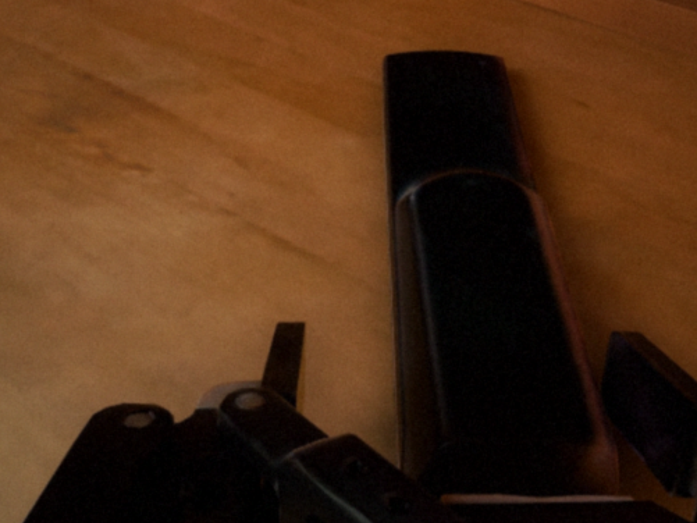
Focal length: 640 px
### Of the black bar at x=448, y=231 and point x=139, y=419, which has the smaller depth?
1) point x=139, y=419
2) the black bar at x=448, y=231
1

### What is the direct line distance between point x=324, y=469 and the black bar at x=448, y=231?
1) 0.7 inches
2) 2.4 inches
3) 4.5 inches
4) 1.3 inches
3

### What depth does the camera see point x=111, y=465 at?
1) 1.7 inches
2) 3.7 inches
2

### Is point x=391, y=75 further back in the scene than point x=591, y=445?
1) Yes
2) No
1

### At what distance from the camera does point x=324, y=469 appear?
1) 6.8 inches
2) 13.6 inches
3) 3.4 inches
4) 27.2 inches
3

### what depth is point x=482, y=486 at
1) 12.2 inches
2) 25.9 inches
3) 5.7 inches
3

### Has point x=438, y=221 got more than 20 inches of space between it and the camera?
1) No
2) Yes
1

